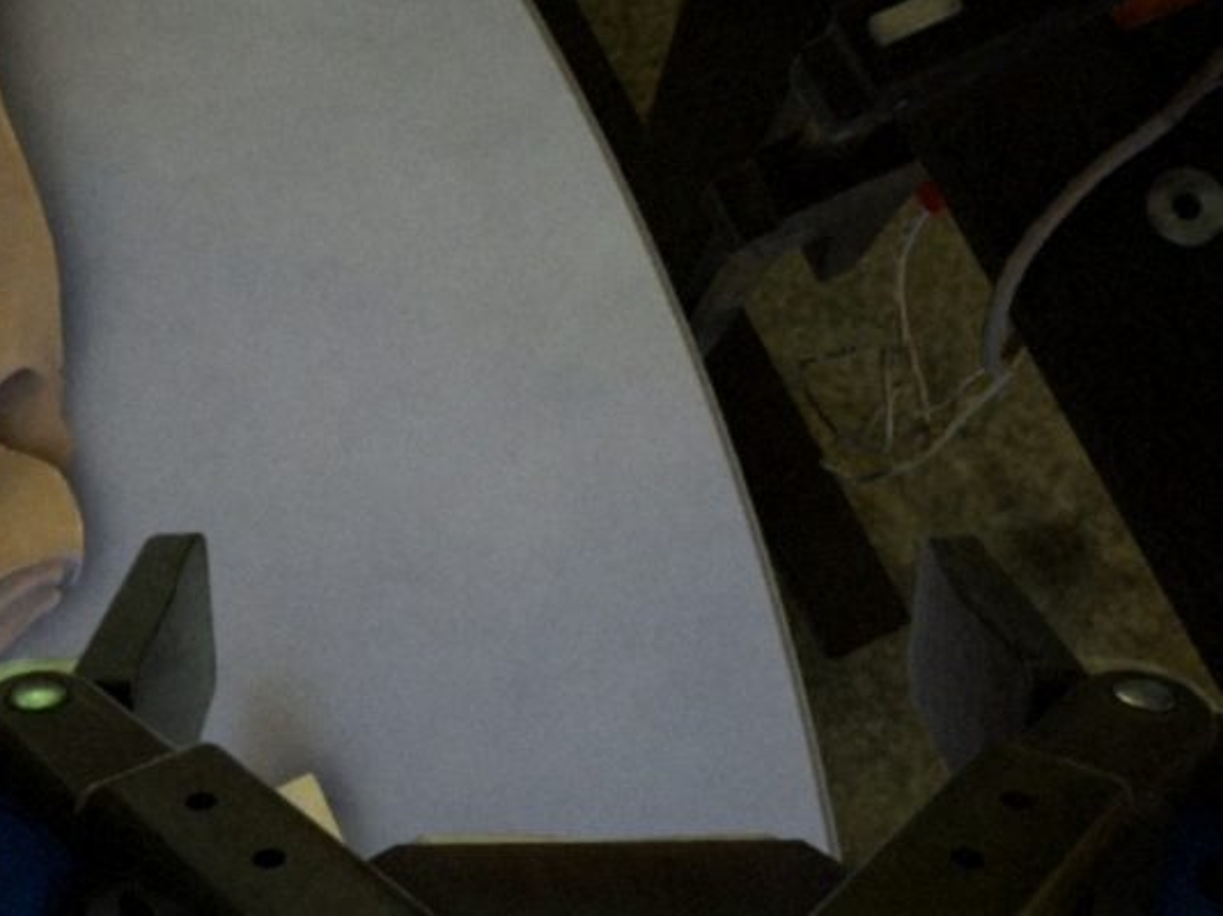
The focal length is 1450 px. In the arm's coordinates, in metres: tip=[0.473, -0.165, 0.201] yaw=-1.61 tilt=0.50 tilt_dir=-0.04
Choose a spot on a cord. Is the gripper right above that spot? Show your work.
Cord: at (1088, 173)
Going straight down, the gripper lands at: (526, 608)
Gap right in the picture ~ 0.125 m
Gap up in the picture ~ 0.095 m
Picture right, in the arm's axes = (cos(yaw), sin(yaw)) = (cos(-1.61), sin(-1.61)) = (-0.039, -0.999)
Picture up, in the arm's axes = (-sin(yaw), cos(yaw)) = (0.999, -0.039)
Move = gap right * picture right + gap up * picture up = 0.125 * (-0.039, -0.999) + 0.095 * (0.999, -0.039) = (0.090, -0.129) m
Goal = tip + move = (0.473, -0.165) + (0.090, -0.129) = (0.563, -0.294) m
Length of the move = sqrt(0.090**2 + (-0.129)**2) = 0.157 m
Lined up (within 0.02 m)? 0.157 >= 0.02, so no
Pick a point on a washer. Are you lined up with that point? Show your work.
Washer: at (1166, 187)
Going straight down, the gripper lands at: (526, 608)
Gap right in the picture ~ 0.152 m
Gap up in the picture ~ 0.099 m
Picture right, in the arm's axes = (cos(yaw), sin(yaw)) = (cos(-1.61), sin(-1.61)) = (-0.039, -0.999)
Picture up, in the arm's axes = (-sin(yaw), cos(yaw)) = (0.999, -0.039)
Move = gap right * picture right + gap up * picture up = 0.152 * (-0.039, -0.999) + 0.099 * (0.999, -0.039) = (0.093, -0.156) m
Goal = tip + move = (0.473, -0.165) + (0.093, -0.156) = (0.566, -0.321) m
Length of the move = sqrt(0.093**2 + (-0.156)**2) = 0.182 m
Lined up (within 0.02 m)? 0.182 >= 0.02, so no
